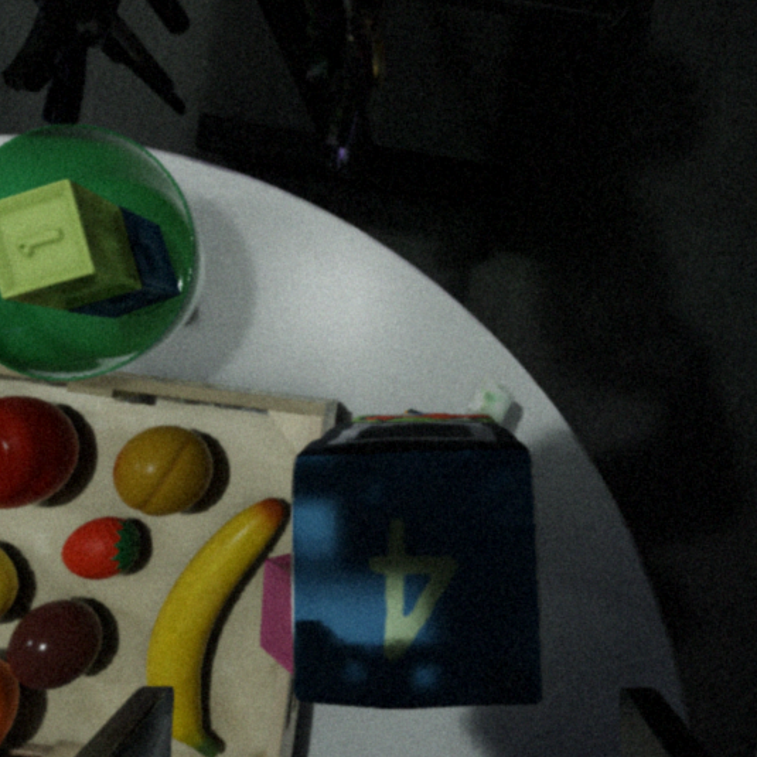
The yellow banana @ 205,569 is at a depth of 38 cm.
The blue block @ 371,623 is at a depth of 18 cm.
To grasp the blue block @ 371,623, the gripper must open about 8 cm.
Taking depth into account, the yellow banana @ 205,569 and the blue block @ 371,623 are 25 cm apart.
